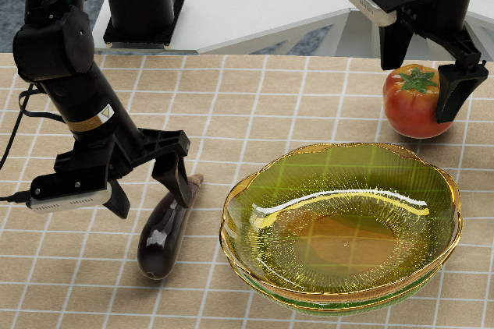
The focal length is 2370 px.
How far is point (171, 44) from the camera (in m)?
2.728
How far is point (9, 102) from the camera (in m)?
2.677
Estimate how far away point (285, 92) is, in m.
2.639
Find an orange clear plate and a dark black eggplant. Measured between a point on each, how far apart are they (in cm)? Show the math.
Orange clear plate: at (299, 242), depth ≈ 242.7 cm
Dark black eggplant: at (152, 258), depth ≈ 240.6 cm
Difference across the image ≈ 15.0 cm
Depth difference = 242.7 - 240.6 = 2.1 cm
Distance = √(difference across the image² + depth difference²) = √(15.0² + 2.1²) = 15.1 cm
